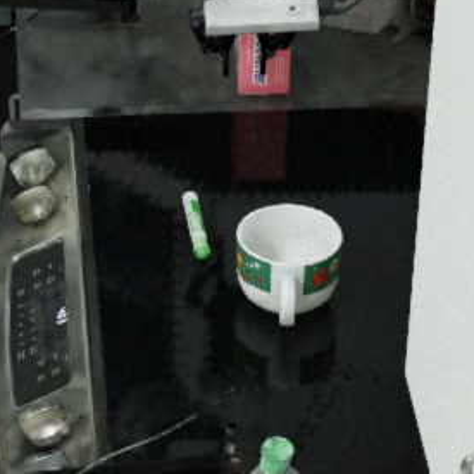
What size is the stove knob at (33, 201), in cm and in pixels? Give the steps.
True span ≈ 5.3 cm
Opposite edges: (17, 211), (53, 190)
Span in the image = sqrt((53 - 17)^2 + (211 - 190)^2) = 42 px
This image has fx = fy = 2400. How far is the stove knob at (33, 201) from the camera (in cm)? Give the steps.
Depth = focal length * true span / span in the image = 2400 * 5.3 / 42 = 302.9 cm
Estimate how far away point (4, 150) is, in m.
3.132
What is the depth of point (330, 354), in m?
2.718
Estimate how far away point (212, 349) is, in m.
2.727
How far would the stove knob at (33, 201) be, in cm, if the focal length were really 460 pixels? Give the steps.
Depth = focal length * true span / span in the image = 460 * 5.3 / 42 = 58.0 cm
